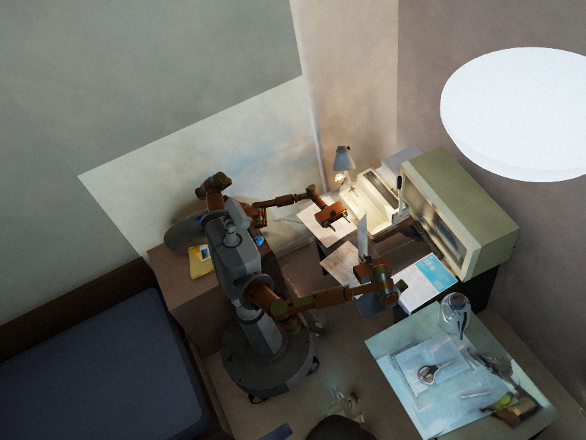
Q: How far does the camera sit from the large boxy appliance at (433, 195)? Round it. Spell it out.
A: Two hundred thirty-nine centimetres
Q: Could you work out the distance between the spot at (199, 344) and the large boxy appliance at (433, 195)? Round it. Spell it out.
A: One hundred seventy-three centimetres
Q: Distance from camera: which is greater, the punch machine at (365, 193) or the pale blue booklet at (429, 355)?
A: The punch machine
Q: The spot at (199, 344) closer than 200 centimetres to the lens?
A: No
